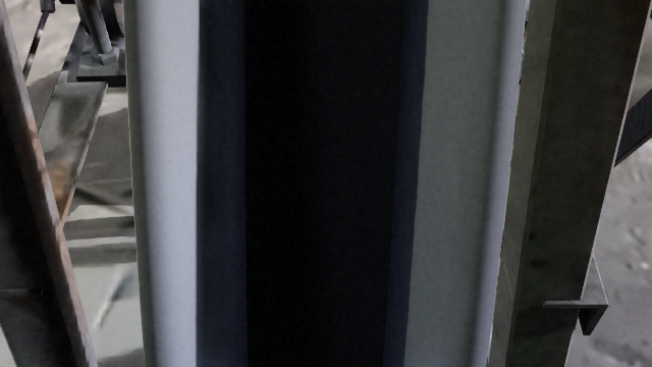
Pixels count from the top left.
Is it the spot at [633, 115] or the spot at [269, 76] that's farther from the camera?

the spot at [633, 115]

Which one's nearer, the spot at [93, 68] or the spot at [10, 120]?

the spot at [10, 120]

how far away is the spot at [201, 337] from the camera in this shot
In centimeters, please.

8.7 centimeters

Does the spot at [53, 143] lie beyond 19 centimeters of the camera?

yes

